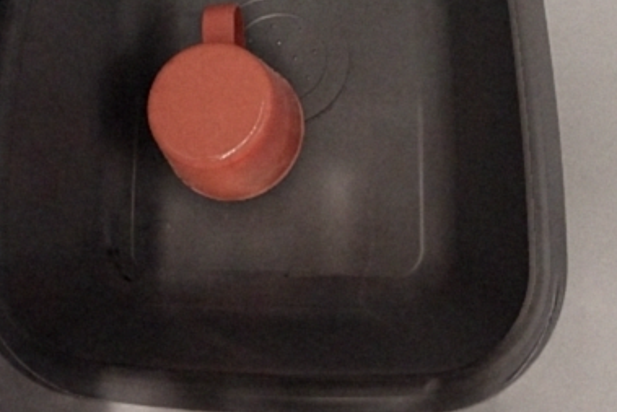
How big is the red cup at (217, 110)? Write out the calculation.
Actual span ~ 4.9 cm
Opposite edges: (159, 148), (278, 71)
Span in the image = sqrt((278 - 159)**2 + (148 - 71)**2) = 142 px
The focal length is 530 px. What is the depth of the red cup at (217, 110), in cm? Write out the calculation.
Depth = focal length * actual span / span in the image = 530 * 4.9 / 142 = 18.3 cm
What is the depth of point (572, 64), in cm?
14.6
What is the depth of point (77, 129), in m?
0.18
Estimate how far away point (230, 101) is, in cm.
16.8
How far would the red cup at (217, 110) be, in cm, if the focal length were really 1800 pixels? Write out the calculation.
Depth = focal length * actual span / span in the image = 1800 * 4.9 / 142 = 62.1 cm
